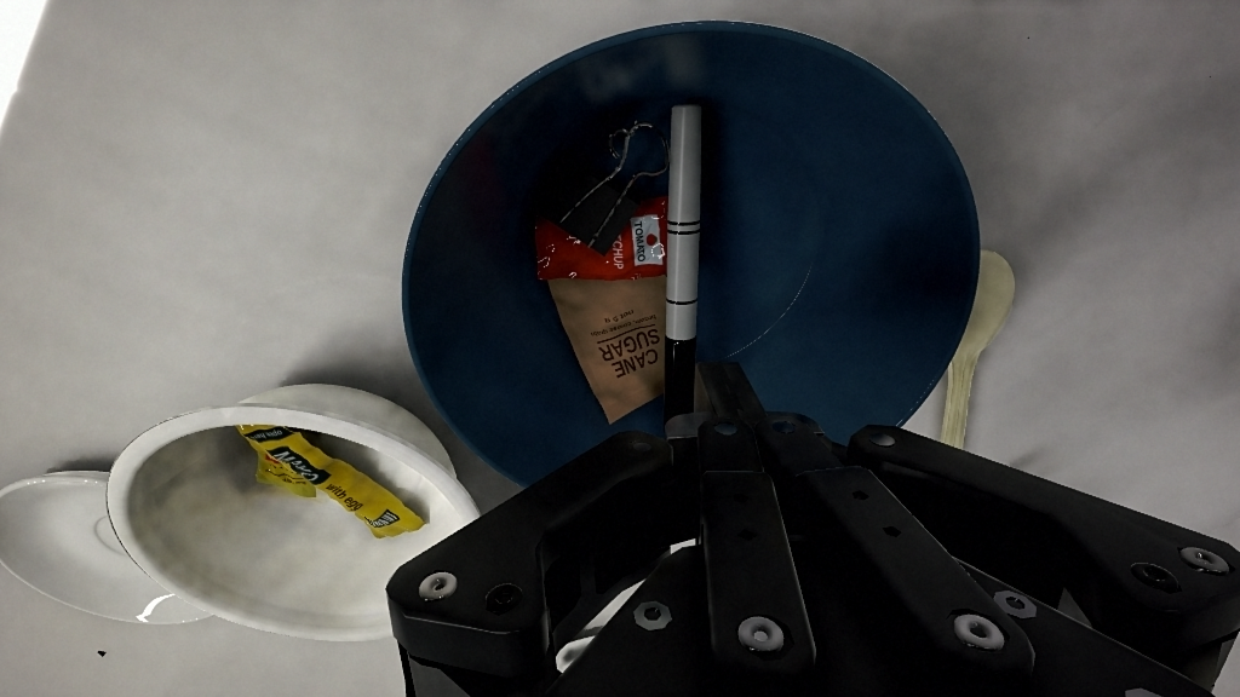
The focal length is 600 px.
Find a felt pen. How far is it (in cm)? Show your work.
Pixel: (681, 304)
Edges: (680, 339), (686, 104)
Size in the image = √((686 - 680)² + (339 - 104)²) = 235 px
Real size ≈ 8.3 cm
Distance from the camera = focal length · real size / size in the image = 600 · 8.3 / 235 = 21.2 cm
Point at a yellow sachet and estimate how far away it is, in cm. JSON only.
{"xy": [323, 477], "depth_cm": 27.8}
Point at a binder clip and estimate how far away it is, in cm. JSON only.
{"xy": [589, 203], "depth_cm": 21.8}
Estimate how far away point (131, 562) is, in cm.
33.3
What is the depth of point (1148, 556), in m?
0.088
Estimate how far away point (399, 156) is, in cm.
21.7
